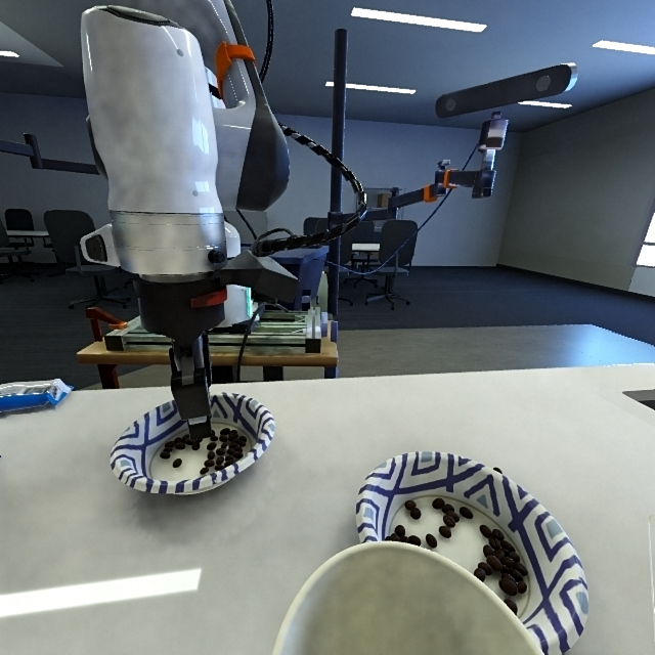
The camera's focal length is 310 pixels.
- the patterned bowl at pixel 145,435 → the spot at 166,217 length: 9 in.
- farther of the spot at 498,581 and the patterned bowl at pixel 145,435: The patterned bowl at pixel 145,435.
- camera depth of the wrapped snack bar at pixel 46,393: 16 in.
- direct distance the wrapped snack bar at pixel 46,393–the spot at 264,493: 13 in.
